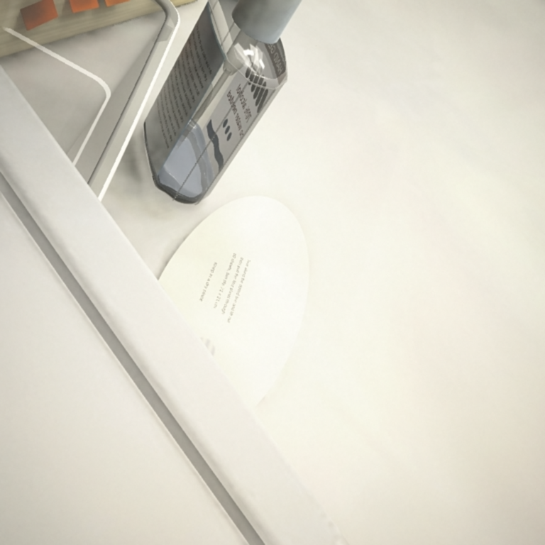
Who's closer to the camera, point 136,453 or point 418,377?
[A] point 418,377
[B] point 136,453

[B]

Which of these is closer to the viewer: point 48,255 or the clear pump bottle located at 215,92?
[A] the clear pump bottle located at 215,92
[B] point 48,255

[B]

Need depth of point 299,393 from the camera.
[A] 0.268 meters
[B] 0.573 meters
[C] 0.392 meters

[C]

